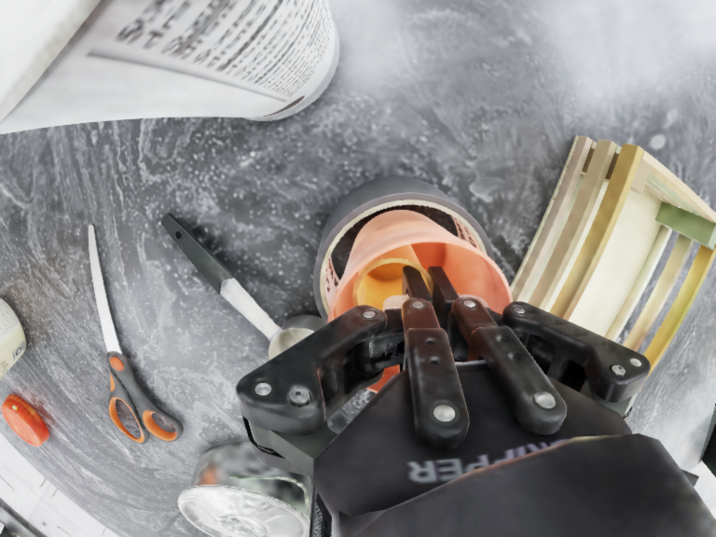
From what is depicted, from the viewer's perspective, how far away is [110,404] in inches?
10.00

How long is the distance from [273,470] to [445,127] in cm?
28.3

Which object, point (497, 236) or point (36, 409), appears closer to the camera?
point (497, 236)

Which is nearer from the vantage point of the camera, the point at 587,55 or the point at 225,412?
the point at 587,55

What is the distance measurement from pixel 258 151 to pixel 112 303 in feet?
0.533

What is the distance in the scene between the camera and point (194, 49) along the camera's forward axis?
4.2 cm

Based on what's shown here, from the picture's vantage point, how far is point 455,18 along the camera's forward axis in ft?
0.524

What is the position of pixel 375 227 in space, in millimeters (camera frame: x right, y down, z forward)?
(8, -20, 174)

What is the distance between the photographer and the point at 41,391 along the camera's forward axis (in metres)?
0.269

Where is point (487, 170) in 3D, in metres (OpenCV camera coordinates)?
(0.075, -0.057, 0.195)

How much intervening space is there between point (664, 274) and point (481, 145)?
0.549 ft

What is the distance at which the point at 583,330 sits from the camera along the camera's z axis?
107mm

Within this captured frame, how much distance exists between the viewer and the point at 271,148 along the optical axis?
189mm

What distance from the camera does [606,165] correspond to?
156mm

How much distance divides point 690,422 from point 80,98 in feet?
2.046

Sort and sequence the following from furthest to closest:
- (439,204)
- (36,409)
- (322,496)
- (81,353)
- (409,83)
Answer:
(36,409) > (81,353) > (409,83) > (439,204) > (322,496)

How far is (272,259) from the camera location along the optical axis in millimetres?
214
